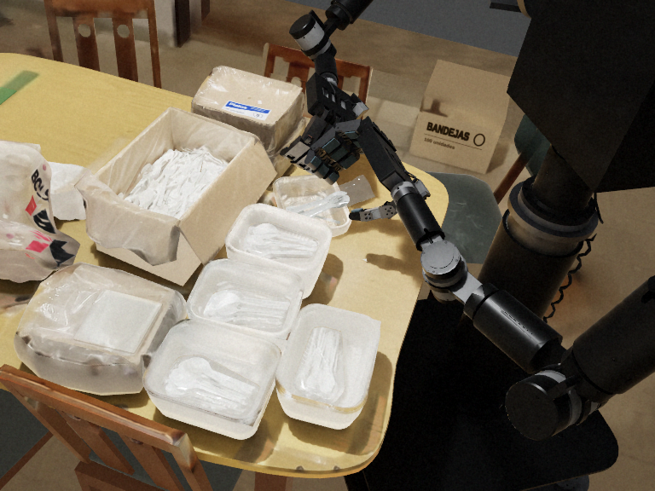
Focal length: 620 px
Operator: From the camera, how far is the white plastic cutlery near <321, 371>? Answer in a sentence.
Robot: Measured from the camera, the white plastic cutlery near <321, 371> is 1.00 m away.
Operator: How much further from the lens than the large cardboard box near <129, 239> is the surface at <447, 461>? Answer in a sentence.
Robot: With the large cardboard box near <129, 239> set to zero depth, the surface at <447, 461> sits at 0.33 m.
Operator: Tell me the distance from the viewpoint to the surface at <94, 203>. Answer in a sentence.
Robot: The estimated depth of the surface at <94, 203> from the camera is 1.09 m.
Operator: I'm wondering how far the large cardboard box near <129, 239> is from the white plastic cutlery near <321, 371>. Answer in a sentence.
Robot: The distance from the white plastic cutlery near <321, 371> to the large cardboard box near <129, 239> is 0.40 m.
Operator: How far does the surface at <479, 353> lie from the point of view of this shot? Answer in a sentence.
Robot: Looking through the camera, the surface at <479, 353> is about 1.36 m away.
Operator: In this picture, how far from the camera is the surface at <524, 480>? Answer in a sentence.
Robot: In camera coordinates, the surface at <524, 480> has a depth of 1.38 m.
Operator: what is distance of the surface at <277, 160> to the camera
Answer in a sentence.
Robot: The distance between the camera and the surface at <277, 160> comes out to 1.38 m.
